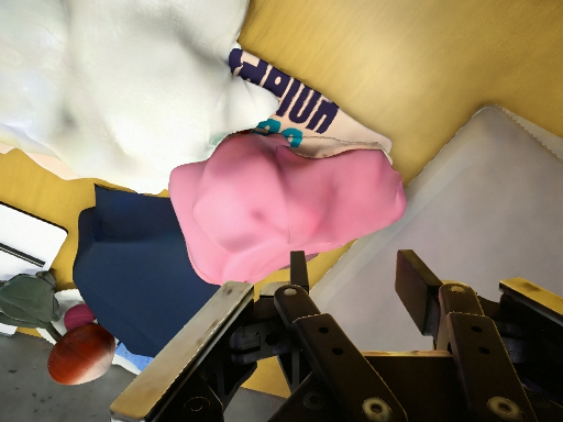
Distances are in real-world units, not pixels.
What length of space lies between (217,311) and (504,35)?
336mm

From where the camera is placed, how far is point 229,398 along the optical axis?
110mm

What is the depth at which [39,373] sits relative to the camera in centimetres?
56.7

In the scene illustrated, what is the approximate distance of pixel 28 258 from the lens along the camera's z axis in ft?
1.472

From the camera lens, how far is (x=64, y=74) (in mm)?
266

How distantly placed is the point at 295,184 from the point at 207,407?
0.250 m

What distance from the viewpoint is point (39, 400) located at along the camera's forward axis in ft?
1.788

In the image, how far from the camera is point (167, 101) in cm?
28.1

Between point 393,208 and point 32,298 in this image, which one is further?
point 32,298

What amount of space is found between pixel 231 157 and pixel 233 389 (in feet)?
0.697

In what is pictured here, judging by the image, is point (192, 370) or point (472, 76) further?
point (472, 76)

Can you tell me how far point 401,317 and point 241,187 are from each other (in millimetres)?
202

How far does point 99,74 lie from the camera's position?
0.278m

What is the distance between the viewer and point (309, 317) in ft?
0.336

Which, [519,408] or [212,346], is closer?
[519,408]

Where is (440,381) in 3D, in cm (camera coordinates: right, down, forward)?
(3.9, 4.2, 8.6)

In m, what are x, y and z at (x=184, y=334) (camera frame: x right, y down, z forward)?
(-0.027, 0.034, 0.096)

